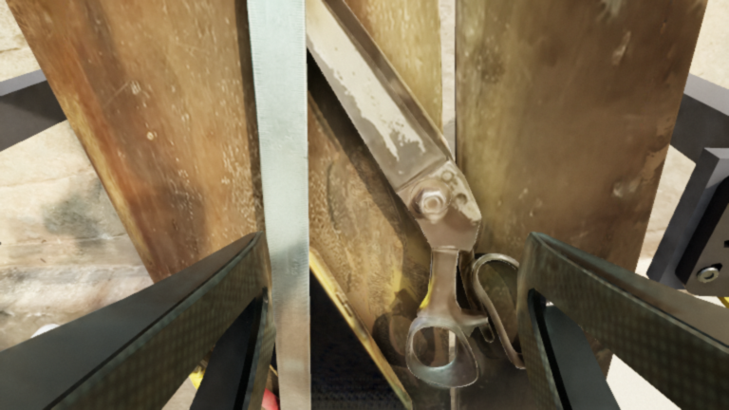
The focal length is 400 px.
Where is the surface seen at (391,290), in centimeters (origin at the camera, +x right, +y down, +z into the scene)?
(1.7, 5.4, 25.4)

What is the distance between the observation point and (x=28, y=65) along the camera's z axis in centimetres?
71.8

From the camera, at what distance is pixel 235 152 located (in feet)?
0.70

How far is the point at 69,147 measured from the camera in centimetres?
80.0

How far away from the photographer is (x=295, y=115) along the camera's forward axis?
0.18 metres

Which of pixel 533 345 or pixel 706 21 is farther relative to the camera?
pixel 706 21

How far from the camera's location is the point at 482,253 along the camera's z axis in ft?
0.76

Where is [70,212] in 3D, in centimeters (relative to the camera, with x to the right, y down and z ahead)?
(-64.0, 1.6, 88.1)

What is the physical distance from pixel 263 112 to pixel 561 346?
0.15 metres

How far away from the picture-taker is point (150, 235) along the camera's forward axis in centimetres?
24.9

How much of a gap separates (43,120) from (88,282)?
660 millimetres

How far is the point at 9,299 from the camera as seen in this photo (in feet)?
2.97

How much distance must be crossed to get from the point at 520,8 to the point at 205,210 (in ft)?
0.62

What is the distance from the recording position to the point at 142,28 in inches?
7.21

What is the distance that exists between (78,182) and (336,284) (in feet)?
2.74

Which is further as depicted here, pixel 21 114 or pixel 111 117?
pixel 21 114

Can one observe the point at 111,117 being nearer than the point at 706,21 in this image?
Yes
